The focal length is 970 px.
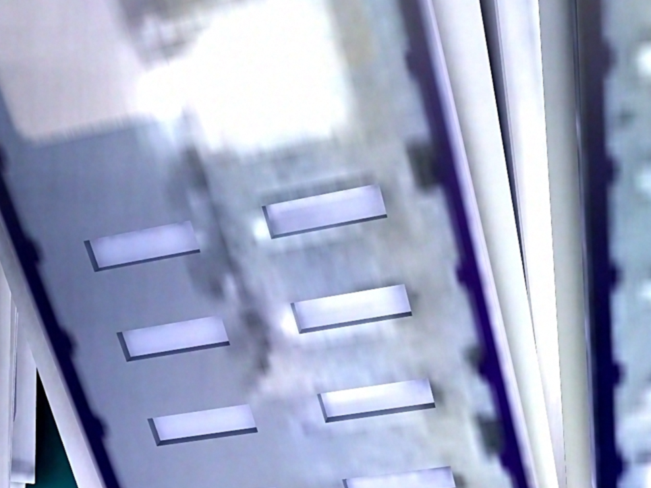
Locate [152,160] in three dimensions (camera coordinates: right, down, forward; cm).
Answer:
(-2.7, -1.3, 15.1)

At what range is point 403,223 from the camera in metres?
0.147

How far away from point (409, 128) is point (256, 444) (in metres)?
0.062

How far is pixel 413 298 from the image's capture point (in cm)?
15.1

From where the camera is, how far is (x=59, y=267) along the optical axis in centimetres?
16.1

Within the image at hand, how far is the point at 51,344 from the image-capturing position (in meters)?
0.167

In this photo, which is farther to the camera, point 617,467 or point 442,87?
point 617,467

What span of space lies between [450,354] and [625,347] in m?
0.028

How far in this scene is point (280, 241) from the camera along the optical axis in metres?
0.152

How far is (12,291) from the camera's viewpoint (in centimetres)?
16.9

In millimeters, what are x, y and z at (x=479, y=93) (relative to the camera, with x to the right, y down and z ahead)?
(23, -22, 141)

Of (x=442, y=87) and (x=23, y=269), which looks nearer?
(x=442, y=87)

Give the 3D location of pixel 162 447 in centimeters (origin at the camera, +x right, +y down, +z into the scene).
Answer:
(-2.8, 3.6, 17.1)

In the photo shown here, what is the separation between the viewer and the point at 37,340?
0.564ft

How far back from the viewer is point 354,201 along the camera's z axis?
14.9 cm

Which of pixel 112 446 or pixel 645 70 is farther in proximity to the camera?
pixel 112 446

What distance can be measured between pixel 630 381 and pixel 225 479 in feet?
0.233

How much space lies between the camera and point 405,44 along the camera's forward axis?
13.7cm

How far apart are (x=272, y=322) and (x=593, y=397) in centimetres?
5.3

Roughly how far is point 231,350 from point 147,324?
0.048 ft
